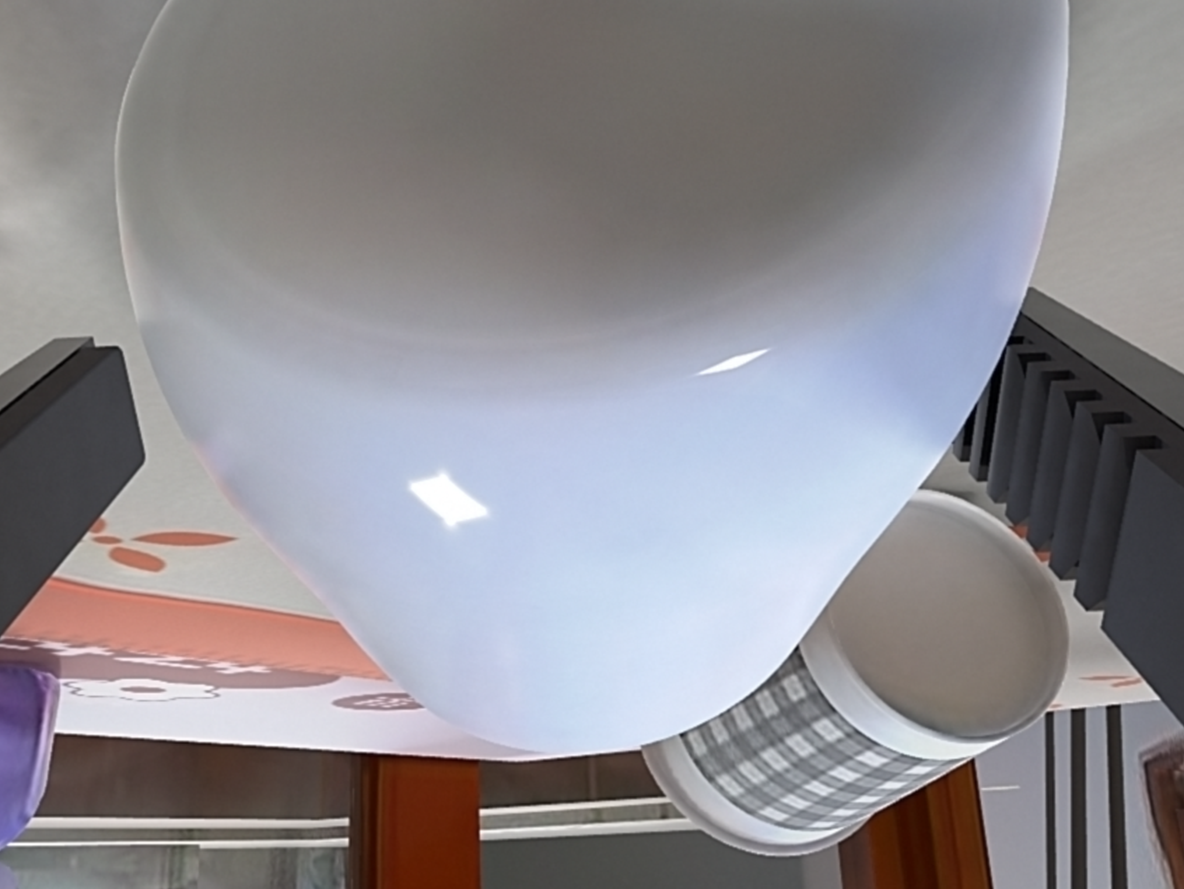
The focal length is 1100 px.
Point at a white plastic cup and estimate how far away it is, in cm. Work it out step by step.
Pixel: (658, 209)
Opposite edges: (131, 298), (1023, 298)
Span in the image = 1023 − 131 = 892 px
True span ≈ 5.0 cm
Distance from the camera = focal length × true span / span in the image = 1100 × 5.0 / 892 = 6.2 cm
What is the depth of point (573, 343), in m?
0.054
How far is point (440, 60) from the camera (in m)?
0.062
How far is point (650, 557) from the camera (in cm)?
6.8
